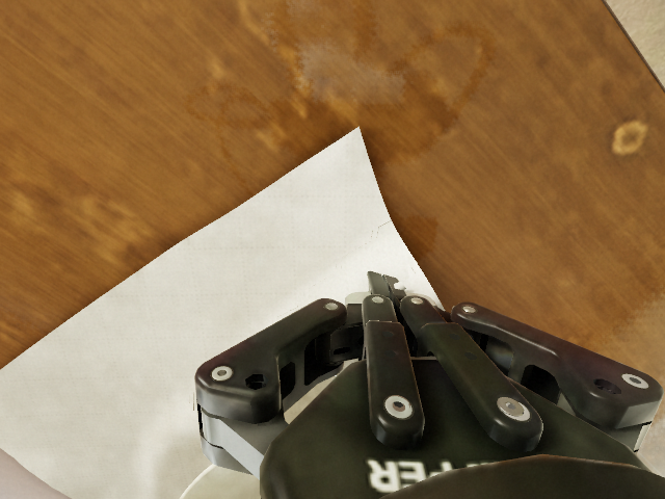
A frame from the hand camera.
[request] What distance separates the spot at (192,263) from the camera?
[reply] approx. 167 mm
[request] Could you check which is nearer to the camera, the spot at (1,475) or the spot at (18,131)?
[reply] the spot at (18,131)
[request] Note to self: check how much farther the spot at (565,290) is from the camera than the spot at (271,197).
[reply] approx. 27 mm
